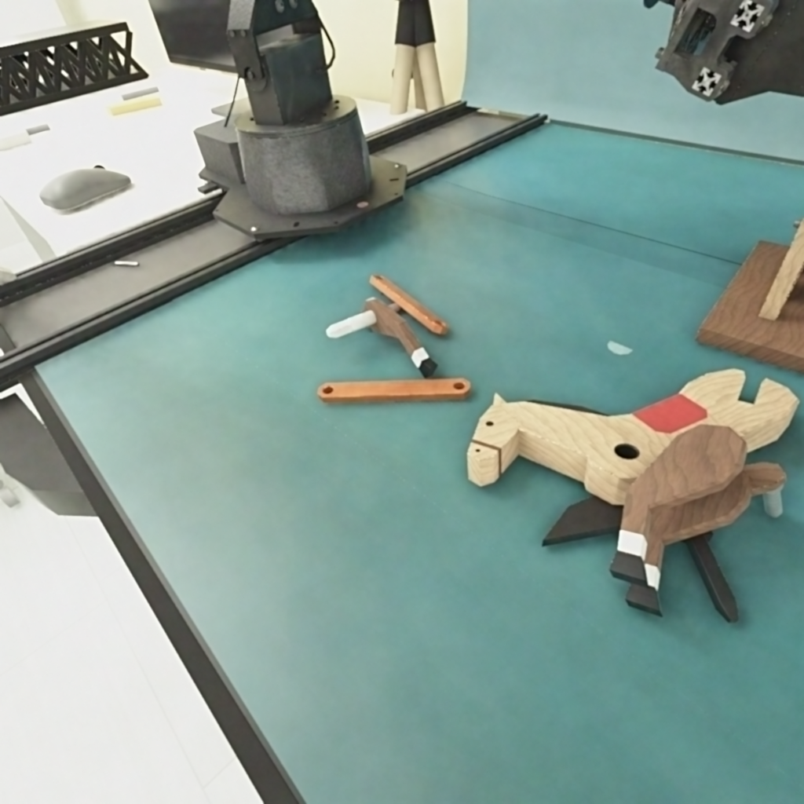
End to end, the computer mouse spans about 10.2 cm.
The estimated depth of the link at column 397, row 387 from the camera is 34.5 cm.
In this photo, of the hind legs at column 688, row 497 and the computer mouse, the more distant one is the computer mouse.
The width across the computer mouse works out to 4.6 cm.
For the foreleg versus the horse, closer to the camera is the horse.
